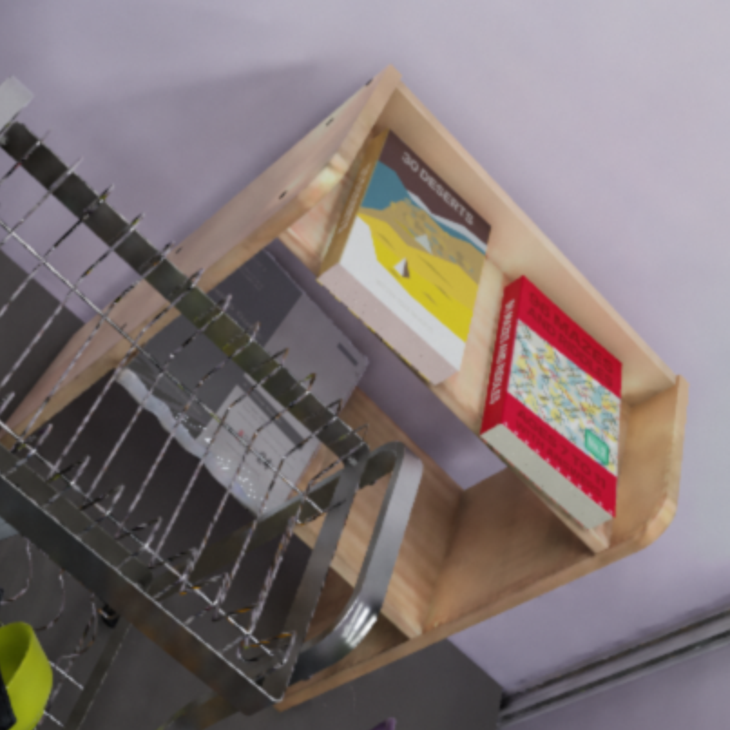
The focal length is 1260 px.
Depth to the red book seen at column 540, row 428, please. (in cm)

99.8 cm

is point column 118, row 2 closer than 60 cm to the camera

Nope

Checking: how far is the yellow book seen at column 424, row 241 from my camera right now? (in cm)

100.6 cm

